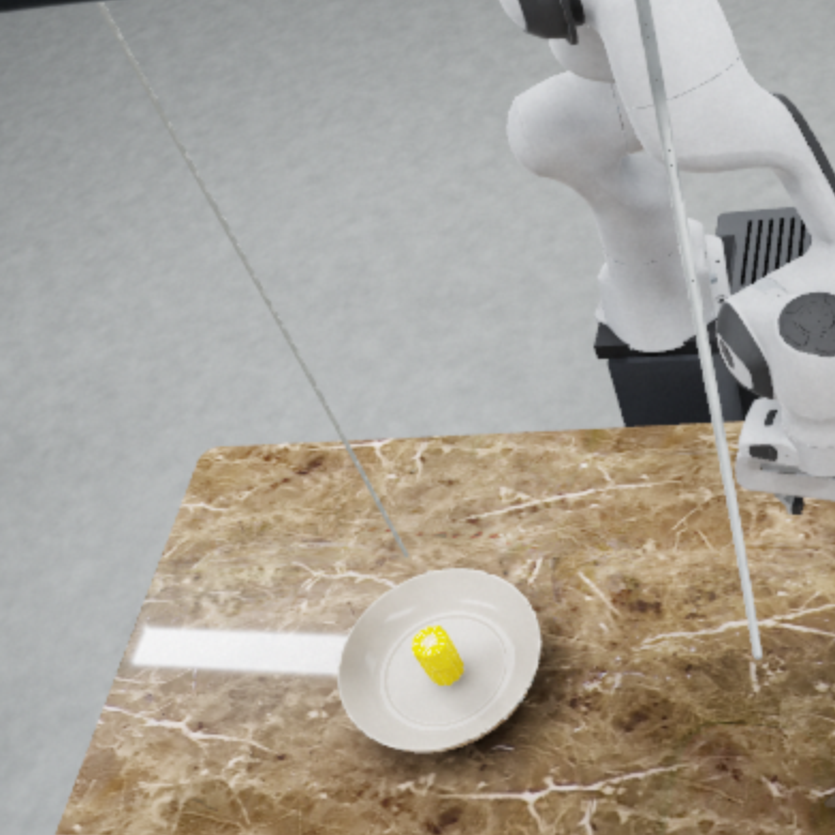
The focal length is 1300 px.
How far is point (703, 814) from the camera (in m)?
1.356
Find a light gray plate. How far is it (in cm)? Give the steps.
Location: (485, 603)
Endpoints: (339, 659), (538, 659)
Apparent span = 538 - 339 = 199 px
Physical span ≈ 24.5 cm
Depth = focal length × physical span / apparent span = 1300 × 24.5 / 199 = 160.1 cm
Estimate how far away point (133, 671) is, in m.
1.694
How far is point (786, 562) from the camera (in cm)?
150.7
